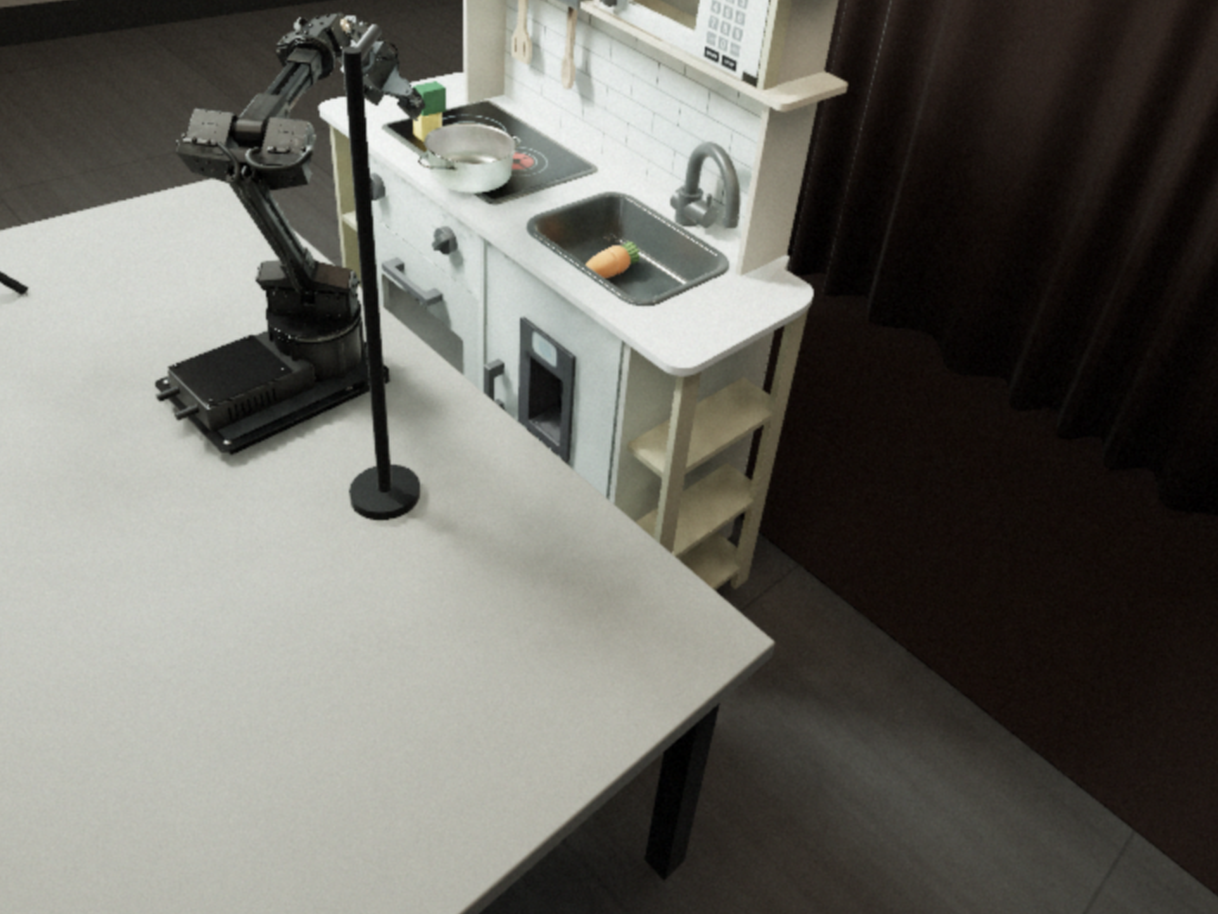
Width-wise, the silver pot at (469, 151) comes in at 0.12 m.
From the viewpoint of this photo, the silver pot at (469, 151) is 1.43 m away.
